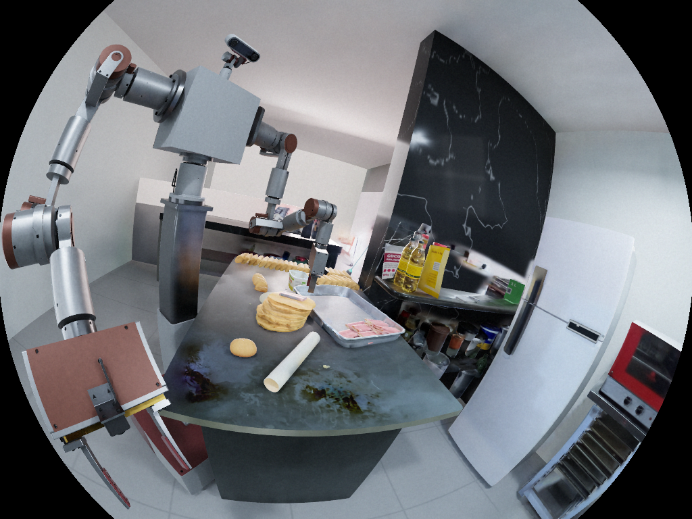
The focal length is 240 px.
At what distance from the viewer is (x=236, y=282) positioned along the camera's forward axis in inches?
41.18

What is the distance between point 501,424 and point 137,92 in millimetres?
2203

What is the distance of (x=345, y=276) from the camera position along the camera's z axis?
1.562m

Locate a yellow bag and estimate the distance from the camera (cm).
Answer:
(435, 254), 121.6 cm

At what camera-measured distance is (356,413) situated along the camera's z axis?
1.612 ft

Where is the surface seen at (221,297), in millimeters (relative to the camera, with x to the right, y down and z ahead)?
(-501, 151, 867)

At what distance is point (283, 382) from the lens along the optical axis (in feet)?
1.653

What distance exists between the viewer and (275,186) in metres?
0.952

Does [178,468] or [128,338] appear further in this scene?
[178,468]

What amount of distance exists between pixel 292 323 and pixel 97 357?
0.678 m

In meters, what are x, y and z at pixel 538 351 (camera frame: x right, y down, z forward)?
(1.082, 0.519, 0.973)

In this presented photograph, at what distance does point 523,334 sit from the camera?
110.9cm

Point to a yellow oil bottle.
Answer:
(412, 282)

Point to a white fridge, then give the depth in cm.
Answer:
[545,349], 93.1 cm

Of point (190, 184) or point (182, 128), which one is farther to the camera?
point (190, 184)

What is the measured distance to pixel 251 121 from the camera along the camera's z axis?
703 millimetres

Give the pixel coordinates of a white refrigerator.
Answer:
(582, 272)

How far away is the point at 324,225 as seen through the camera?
851mm

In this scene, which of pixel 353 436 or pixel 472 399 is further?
pixel 472 399

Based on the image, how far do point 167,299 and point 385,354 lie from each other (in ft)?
2.634

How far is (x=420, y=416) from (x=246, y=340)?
51.3cm
